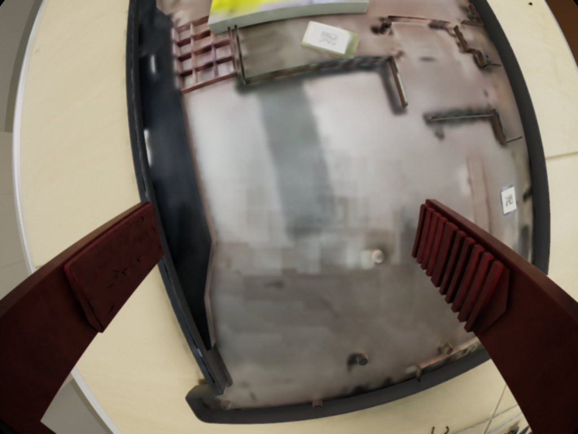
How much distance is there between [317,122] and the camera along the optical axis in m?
0.103

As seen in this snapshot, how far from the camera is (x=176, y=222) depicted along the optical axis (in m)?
0.102

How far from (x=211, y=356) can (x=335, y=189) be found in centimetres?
10.6

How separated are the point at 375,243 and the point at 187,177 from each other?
0.089 meters

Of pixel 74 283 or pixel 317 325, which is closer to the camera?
pixel 74 283

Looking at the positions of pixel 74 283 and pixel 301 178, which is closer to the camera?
pixel 74 283

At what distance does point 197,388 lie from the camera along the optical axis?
0.118m

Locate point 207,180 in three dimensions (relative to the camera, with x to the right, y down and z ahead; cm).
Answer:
(-3.7, -1.6, 10.7)

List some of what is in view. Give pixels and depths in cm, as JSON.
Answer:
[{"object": "small rectangular block", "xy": [342, 49], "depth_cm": 9.5}]

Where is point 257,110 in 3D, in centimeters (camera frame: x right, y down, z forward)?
(-1.4, -4.8, 10.3)

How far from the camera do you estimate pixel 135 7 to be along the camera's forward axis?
86 mm

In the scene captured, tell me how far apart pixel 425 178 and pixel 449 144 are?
2.3 centimetres

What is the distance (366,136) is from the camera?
0.337 ft

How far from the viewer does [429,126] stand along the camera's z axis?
0.101m

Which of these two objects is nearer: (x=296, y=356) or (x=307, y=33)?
(x=307, y=33)

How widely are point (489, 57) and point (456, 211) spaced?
0.325 ft

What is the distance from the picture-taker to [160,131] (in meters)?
0.098

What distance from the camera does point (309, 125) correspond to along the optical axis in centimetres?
10.3
